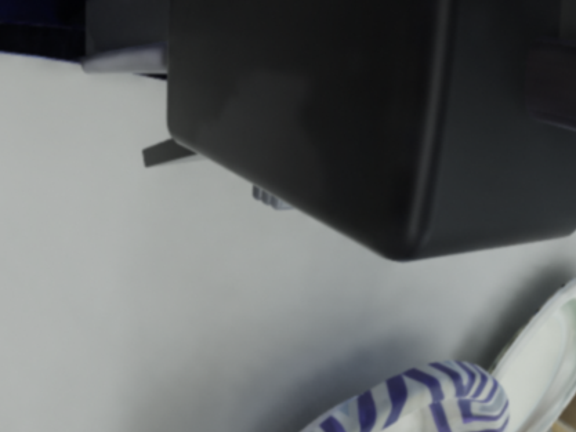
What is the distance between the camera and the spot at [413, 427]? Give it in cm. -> Roughly 21.2 cm.
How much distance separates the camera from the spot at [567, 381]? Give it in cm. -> Roughly 29.9 cm.
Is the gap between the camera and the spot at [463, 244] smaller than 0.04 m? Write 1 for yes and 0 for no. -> 1
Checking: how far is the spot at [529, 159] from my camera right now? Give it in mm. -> Roughly 25 mm.
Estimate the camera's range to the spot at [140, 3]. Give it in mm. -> Roughly 82 mm.
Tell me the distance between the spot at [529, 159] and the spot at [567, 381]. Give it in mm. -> Roughly 346 mm.
